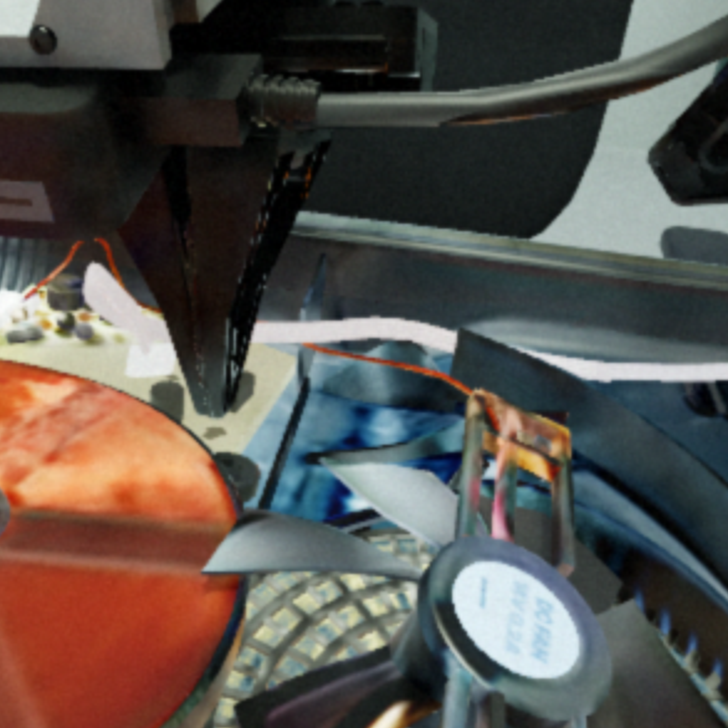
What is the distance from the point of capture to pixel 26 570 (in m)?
0.167

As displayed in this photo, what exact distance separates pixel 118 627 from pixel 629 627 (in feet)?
0.362

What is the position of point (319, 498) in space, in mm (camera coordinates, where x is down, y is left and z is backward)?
(36, 13, -245)

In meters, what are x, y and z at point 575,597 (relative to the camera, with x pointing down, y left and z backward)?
(0.046, -0.041, -0.186)

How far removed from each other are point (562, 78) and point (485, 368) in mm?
128

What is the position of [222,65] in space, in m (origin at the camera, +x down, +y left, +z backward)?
(-0.048, 0.023, -0.143)

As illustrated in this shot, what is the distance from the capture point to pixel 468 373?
0.263 metres

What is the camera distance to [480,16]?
79.2cm

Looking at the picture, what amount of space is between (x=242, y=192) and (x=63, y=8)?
0.073 m

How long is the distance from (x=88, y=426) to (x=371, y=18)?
11.6cm

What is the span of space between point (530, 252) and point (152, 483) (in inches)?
6.12

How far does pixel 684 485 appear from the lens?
8.98 inches

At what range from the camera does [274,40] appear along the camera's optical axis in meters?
0.188

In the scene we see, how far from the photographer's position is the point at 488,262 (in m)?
0.301

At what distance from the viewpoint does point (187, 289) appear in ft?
0.704

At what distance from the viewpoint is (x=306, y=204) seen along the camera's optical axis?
0.911 m

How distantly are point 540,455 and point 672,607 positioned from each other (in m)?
0.045

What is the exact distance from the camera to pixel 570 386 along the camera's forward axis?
0.813 feet
